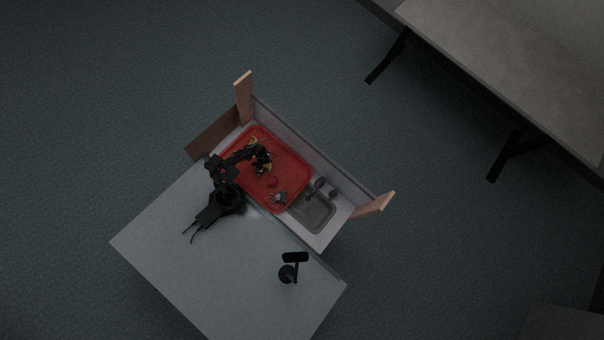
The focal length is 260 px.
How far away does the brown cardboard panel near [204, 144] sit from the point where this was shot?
1.18 m
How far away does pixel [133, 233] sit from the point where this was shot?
1.10 m
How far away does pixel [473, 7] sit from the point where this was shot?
1.85 m
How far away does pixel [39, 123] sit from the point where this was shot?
1.89 m
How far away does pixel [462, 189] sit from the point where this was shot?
2.25 m
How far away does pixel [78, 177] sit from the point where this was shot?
1.82 m
